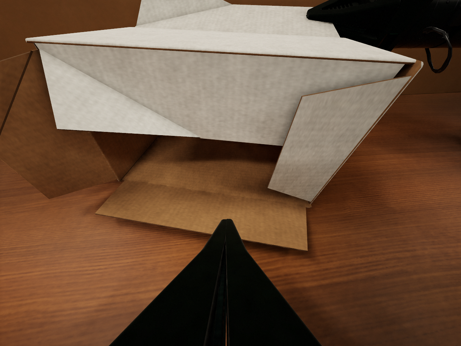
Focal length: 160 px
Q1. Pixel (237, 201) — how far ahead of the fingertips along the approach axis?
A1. 0.083 metres

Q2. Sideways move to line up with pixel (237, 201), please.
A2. 0.009 metres to the right

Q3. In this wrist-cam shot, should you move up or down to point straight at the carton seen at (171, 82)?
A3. up

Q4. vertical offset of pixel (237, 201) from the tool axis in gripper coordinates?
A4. 0.040 metres down

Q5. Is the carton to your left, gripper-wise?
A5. yes

